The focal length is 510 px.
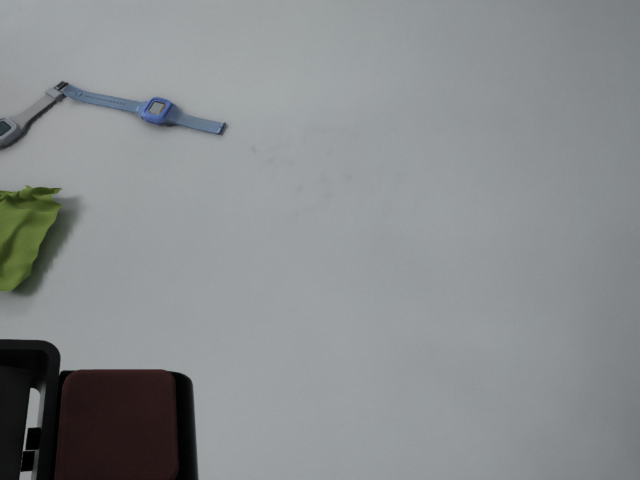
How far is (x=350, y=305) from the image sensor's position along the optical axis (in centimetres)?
48.0

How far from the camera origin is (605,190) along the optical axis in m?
0.521

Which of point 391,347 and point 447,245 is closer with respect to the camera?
point 391,347

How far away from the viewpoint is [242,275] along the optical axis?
0.504 m

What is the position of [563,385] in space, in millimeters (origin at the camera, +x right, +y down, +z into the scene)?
(205, 123, 430)

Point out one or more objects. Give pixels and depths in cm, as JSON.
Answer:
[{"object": "blue watch", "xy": [160, 113], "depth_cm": 60.4}, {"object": "white watch", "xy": [9, 128], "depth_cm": 61.1}]

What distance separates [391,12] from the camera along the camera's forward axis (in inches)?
26.70

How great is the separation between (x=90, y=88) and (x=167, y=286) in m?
0.314

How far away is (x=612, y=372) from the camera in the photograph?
0.433 metres

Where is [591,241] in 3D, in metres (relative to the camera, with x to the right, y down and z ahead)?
(0.262, 0.002, 0.494)

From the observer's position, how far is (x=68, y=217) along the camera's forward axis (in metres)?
0.554

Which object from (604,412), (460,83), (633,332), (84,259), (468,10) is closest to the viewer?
(604,412)

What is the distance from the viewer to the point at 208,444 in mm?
429

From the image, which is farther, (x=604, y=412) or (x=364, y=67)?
(x=364, y=67)

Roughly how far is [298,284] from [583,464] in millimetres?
280

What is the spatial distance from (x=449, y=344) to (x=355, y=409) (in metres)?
0.101

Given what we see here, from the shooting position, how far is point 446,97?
0.598m

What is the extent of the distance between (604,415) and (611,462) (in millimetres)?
36
